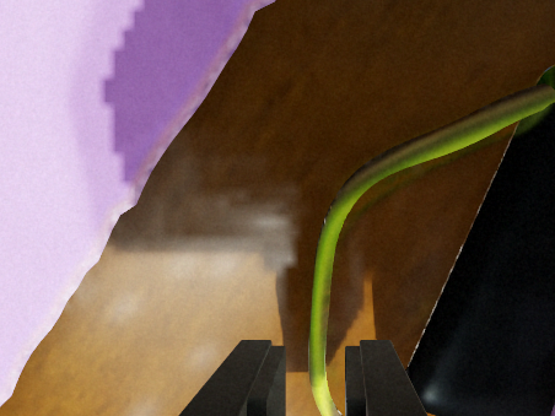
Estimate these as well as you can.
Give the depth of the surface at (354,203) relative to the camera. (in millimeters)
144 millimeters
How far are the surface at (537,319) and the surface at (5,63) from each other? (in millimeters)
129 millimeters
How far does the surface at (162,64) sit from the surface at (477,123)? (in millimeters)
67 millimeters
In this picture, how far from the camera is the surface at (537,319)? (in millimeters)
147 millimeters
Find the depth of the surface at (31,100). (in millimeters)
147 millimeters
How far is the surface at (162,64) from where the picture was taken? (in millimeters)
142 millimeters
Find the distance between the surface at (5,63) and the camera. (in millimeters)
145 millimeters
